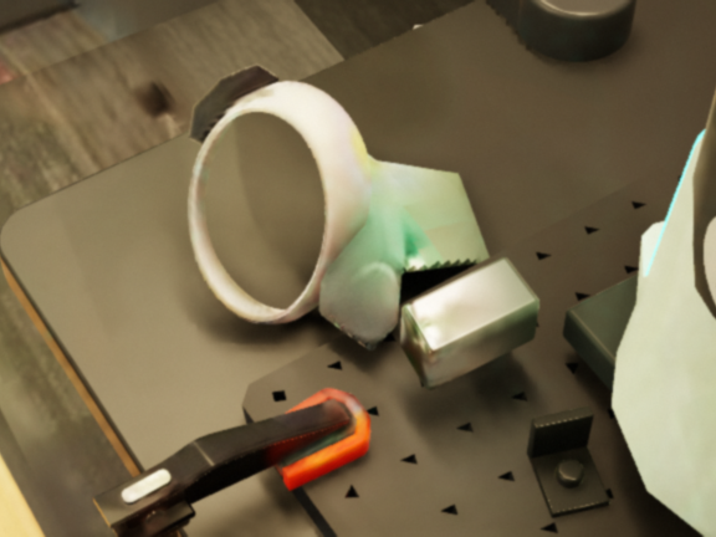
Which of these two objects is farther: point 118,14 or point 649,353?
point 118,14

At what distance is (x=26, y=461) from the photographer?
4.876 feet

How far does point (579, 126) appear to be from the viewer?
25.85 inches

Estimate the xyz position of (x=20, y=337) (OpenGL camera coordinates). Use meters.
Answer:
(-0.376, -0.077, -1.589)

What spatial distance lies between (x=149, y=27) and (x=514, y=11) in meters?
1.287

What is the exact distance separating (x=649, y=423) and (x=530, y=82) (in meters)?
0.236

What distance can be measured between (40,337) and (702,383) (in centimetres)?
122.8

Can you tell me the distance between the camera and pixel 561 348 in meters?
0.562

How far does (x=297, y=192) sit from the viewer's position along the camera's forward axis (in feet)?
2.072

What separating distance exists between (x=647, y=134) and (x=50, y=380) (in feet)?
3.372

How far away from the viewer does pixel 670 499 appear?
48.2 centimetres

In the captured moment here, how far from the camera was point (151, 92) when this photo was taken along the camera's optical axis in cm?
183.6

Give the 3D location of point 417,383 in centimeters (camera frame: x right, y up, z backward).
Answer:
(2.3, -4.4, -55.1)

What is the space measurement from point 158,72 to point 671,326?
146.5 centimetres

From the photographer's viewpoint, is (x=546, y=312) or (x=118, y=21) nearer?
(x=546, y=312)

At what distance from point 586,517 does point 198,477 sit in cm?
13.9

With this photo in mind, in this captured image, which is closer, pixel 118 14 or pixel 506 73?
pixel 506 73

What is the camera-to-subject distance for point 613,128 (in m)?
0.655

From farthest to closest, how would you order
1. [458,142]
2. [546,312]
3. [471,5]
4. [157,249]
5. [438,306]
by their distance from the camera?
[471,5] > [458,142] > [157,249] > [546,312] > [438,306]

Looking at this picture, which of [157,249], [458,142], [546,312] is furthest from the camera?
[458,142]

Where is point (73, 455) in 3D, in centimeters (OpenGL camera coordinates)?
(-29.6, -19.5, -149.1)

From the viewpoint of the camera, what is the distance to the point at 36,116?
1.810m

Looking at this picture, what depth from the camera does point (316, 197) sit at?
630 millimetres
